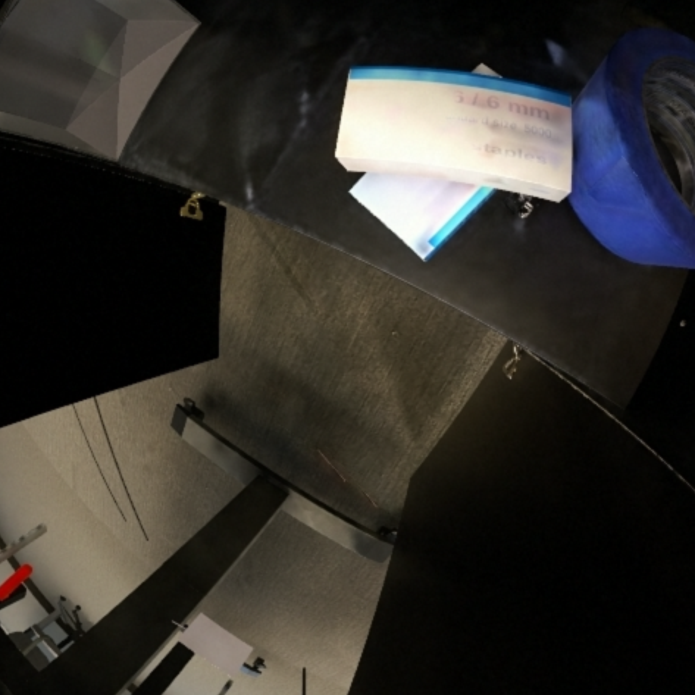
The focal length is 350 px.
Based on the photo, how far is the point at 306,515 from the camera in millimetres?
704

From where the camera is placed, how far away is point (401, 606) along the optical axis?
267mm

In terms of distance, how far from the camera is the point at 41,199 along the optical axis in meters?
0.27

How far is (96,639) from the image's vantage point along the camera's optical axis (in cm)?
23.9

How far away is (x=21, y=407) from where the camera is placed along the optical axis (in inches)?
10.85

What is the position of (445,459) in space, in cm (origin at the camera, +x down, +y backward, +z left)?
(16.3, -47.8, -14.4)

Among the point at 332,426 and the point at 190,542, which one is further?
the point at 332,426

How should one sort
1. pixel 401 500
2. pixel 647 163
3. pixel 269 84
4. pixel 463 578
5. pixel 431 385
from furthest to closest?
pixel 401 500, pixel 431 385, pixel 463 578, pixel 269 84, pixel 647 163

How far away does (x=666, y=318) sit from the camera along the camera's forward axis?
0.15 metres

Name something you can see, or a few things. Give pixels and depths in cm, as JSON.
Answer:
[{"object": "translucent grey box", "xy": [105, 31], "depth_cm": 13.4}, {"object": "white box", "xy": [428, 200], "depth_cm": 16.1}]

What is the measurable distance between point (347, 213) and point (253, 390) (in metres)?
0.67

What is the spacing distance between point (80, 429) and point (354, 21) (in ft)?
4.95

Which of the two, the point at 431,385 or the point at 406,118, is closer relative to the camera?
the point at 406,118

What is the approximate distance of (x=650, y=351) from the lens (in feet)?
0.51

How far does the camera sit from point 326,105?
18.5 cm

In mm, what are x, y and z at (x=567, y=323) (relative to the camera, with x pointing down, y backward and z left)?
(-13, -169, -124)

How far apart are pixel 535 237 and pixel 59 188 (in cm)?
48.1

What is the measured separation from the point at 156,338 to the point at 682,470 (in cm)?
61.8
